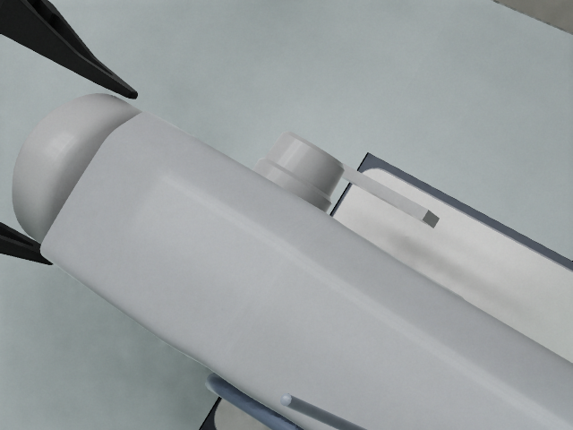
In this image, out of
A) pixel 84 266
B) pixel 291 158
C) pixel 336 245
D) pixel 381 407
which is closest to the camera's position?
pixel 381 407

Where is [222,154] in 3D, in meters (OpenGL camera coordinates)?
(-0.028, 0.027, -0.658)

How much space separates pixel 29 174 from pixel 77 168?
23mm

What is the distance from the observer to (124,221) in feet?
2.15

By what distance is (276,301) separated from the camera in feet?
1.97

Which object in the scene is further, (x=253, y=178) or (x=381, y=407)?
(x=253, y=178)

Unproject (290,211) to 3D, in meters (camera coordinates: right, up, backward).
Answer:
(0.002, 0.001, -0.622)

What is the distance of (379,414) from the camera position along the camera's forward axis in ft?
1.85

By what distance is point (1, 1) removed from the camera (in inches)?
28.01

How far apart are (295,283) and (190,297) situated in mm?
50

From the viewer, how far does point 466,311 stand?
57.1cm

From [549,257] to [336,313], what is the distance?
0.24 meters

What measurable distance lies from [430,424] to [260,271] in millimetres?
103

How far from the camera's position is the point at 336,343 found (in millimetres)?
582

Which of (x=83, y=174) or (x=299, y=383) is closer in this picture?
(x=299, y=383)

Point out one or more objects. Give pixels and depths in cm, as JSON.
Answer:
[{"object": "white sewing machine", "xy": [252, 260], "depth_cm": 61.4}]

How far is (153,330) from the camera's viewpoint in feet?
2.07

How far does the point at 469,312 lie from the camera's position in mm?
570
